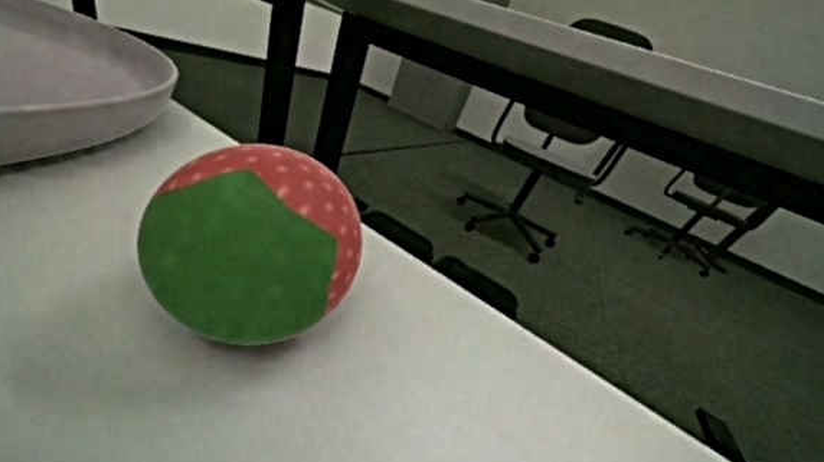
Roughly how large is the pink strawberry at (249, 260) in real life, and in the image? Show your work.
Actual size: about 4.1 cm
Edges: (249, 143), (249, 345)
Apparent size = 345 - 143 = 202 px
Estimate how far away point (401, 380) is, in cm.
8.3
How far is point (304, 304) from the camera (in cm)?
6.0
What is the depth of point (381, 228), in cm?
104.6
